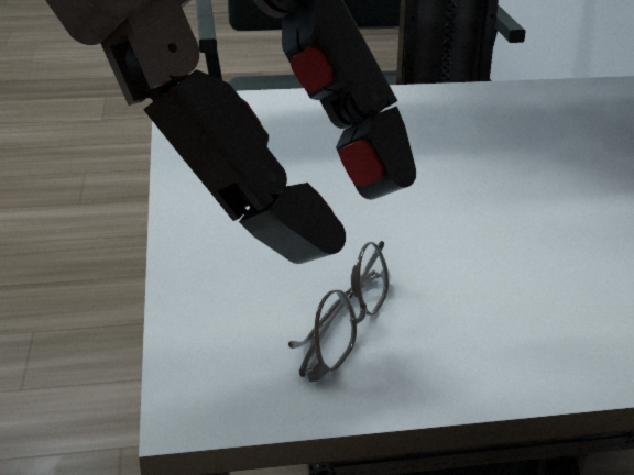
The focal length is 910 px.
| farther from camera (point <332, 444> vs point <495, 166>) | Point <495, 166>. |
| estimated 3D distance, the thin frame glasses @ <341, 341> to point <236, 428> | 102 mm. |
| camera depth of the thin frame glasses @ <341, 341> | 637 mm. |
| range to point <192, 309> | 692 mm. |
| point <271, 98> / point <495, 166> distance | 292 mm. |
